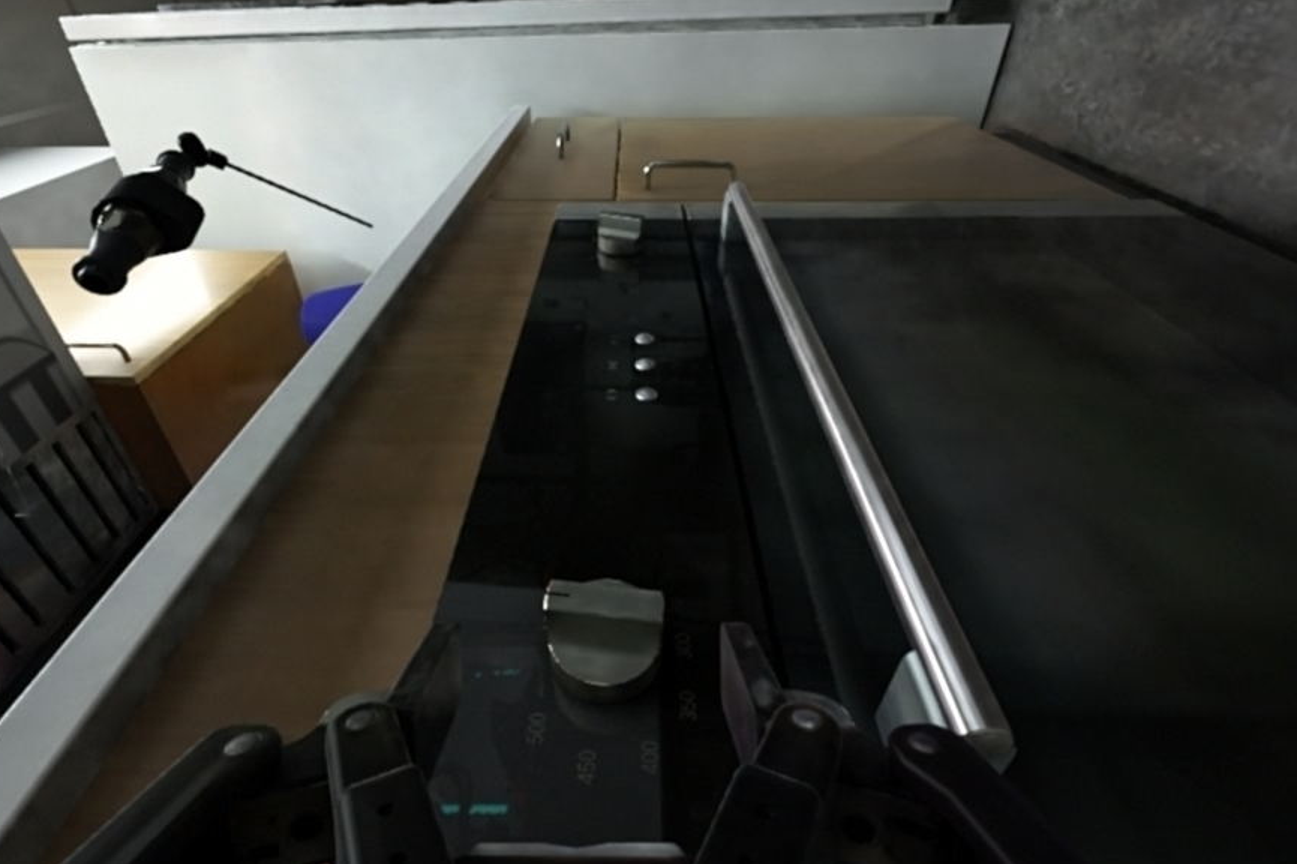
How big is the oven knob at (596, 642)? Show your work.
Physical size ≈ 3.7 cm
Edge pixels: (548, 642), (662, 642)
Size in pixels = 662 − 548 = 114 px
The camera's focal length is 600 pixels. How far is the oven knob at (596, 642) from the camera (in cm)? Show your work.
Depth = focal length × physical size ÷ size in pixels = 600 × 3.7 ÷ 114 = 19.5 cm
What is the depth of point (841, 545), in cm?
24.9
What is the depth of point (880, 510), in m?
0.21
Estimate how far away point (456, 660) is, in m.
0.15
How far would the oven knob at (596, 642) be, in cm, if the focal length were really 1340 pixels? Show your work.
Depth = focal length × physical size ÷ size in pixels = 1340 × 3.7 ÷ 114 = 43.5 cm
